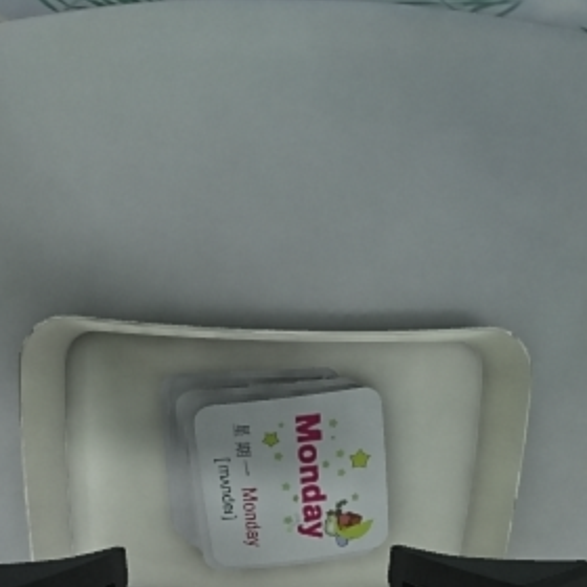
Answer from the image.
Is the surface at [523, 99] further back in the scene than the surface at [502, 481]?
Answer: yes
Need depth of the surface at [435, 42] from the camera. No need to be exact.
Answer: I'd estimate 11 in.
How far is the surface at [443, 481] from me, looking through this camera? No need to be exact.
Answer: 10 in or so.
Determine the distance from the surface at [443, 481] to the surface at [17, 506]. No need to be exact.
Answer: The distance is about 10 in.
